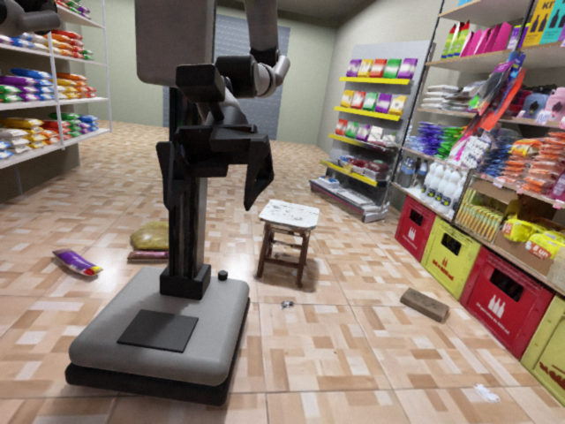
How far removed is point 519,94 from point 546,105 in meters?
0.162

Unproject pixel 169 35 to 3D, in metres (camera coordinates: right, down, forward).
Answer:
(-0.264, -0.413, 0.709)

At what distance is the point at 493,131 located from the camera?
58.98 inches

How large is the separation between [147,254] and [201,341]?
0.838 meters

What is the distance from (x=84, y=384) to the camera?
89.0 centimetres

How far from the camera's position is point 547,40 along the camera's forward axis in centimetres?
131.2

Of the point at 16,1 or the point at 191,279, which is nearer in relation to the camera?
the point at 16,1

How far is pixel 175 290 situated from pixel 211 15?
874 mm

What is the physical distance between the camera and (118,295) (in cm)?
108.1

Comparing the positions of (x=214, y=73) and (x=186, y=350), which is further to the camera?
(x=186, y=350)

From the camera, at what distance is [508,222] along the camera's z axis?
1.396m

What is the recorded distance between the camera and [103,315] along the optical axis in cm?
98.0

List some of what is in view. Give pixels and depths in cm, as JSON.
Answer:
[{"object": "grey-brown rectangular block", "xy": [421, 306], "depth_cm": 154.7}, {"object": "wooden stool", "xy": [276, 216], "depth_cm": 154.3}, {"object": "purple pack", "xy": [68, 258], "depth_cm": 146.8}]

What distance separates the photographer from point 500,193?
57.73 inches

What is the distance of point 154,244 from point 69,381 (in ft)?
2.980

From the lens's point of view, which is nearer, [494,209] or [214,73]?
[214,73]

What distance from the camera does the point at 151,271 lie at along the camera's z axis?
1.238m

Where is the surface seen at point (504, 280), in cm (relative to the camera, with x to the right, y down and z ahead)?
(107.3, 33.1, 145.9)
